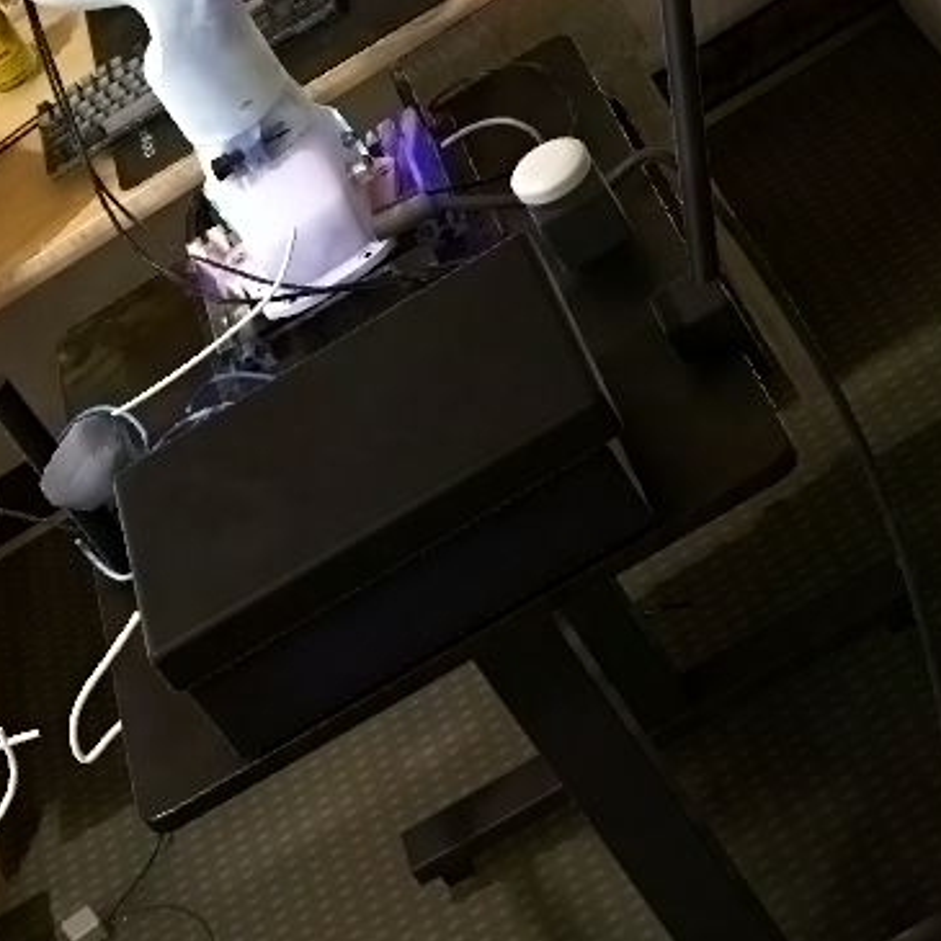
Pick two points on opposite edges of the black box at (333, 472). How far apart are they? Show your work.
Actual size ~ 40.9 cm
Opposite edges: (134, 589), (577, 329)
Apparent size = sqrt((577 - 134)**2 + (589 - 329)**2) = 514 px
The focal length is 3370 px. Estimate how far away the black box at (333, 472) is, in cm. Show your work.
Depth = focal length * actual size / apparent size = 3370 * 40.9 / 514 = 268.2 cm
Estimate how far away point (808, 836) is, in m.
3.376
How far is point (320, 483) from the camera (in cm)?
266.0
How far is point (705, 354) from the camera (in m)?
2.772
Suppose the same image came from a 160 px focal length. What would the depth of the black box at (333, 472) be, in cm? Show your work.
Depth = focal length * actual size / apparent size = 160 * 40.9 / 514 = 12.7 cm
